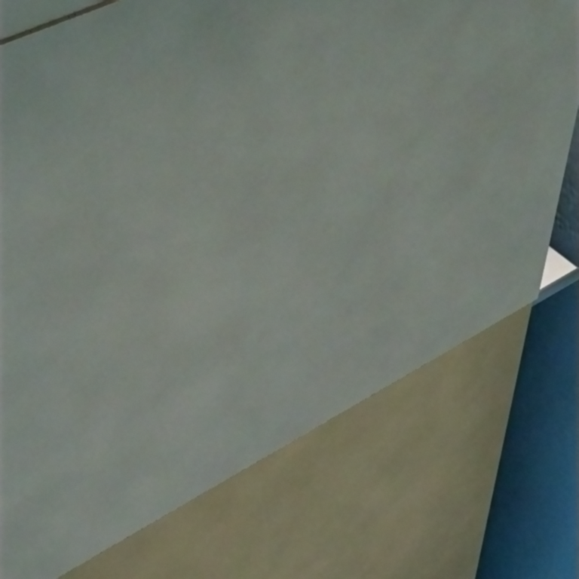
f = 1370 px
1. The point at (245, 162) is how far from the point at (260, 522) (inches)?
~10 inches
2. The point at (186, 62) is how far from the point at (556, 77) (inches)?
~9 inches
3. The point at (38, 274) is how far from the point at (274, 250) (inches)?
~5 inches
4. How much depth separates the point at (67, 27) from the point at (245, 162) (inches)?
~4 inches
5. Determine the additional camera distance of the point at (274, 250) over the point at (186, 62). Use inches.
~4 inches
